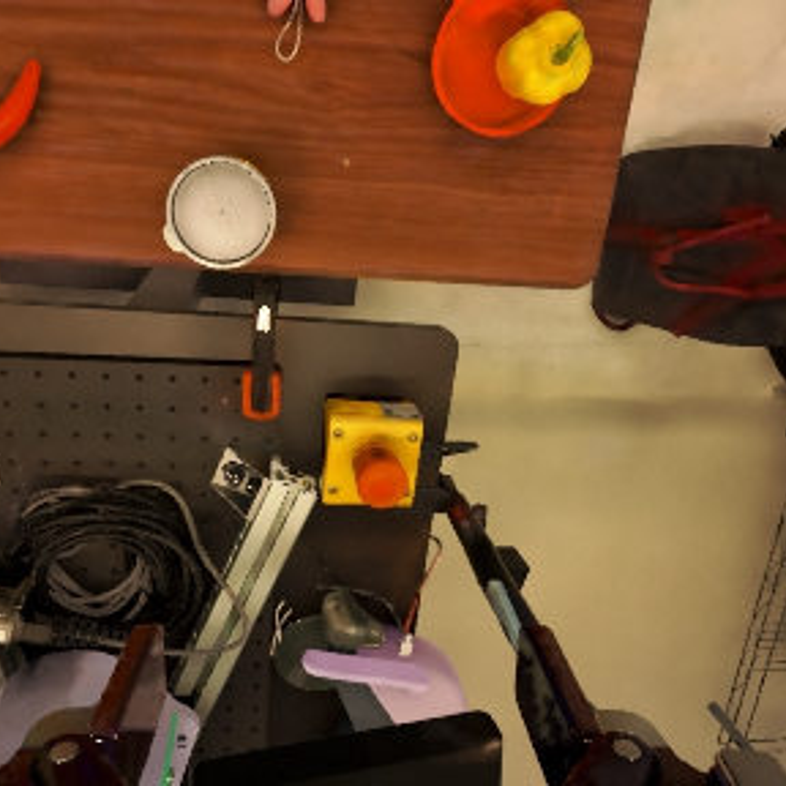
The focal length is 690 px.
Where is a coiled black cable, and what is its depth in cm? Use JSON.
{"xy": [165, 525], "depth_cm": 56.9}
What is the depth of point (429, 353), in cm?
56.4
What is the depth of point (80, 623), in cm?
56.0
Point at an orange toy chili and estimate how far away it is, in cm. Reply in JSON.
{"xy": [20, 102], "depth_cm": 42.1}
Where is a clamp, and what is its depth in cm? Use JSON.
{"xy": [268, 405], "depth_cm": 54.2}
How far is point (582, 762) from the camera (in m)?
0.121
